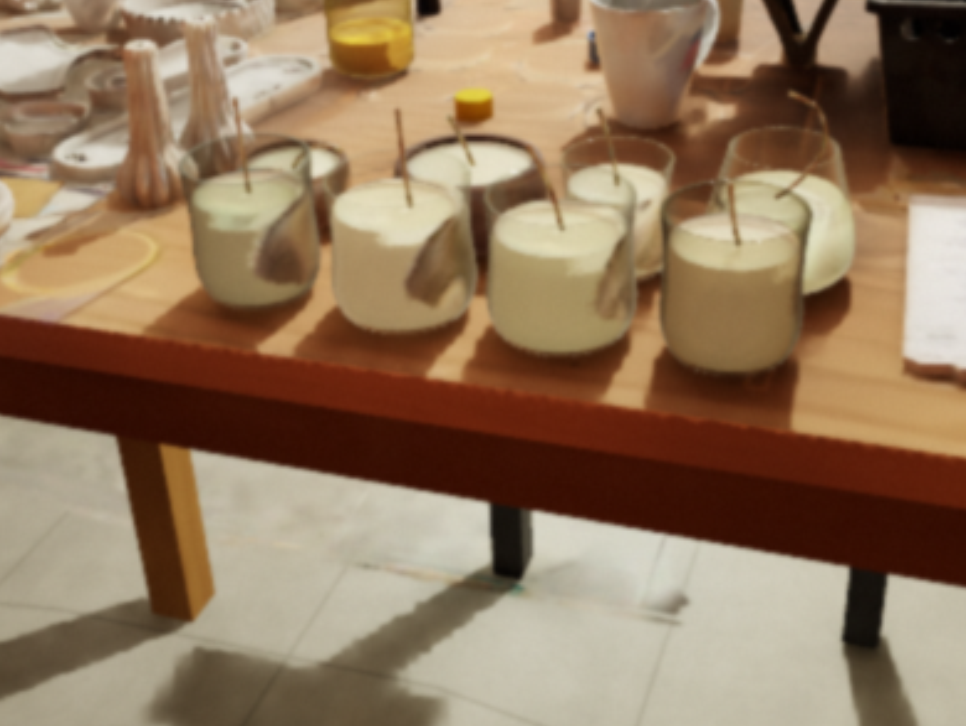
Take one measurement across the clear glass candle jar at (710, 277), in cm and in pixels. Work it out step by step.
True size: about 6.8 cm
Opposite edges: (661, 277), (801, 277)
Size in the image = 801 - 661 = 140 px
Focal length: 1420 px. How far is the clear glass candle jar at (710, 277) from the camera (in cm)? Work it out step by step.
Distance = focal length * true size / size in the image = 1420 * 6.8 / 140 = 69.0 cm
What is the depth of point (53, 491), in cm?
205.4
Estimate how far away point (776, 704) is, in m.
1.620
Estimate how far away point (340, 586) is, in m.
1.840
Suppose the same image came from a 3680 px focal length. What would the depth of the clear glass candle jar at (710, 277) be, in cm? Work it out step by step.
Distance = focal length * true size / size in the image = 3680 * 6.8 / 140 = 178.7 cm
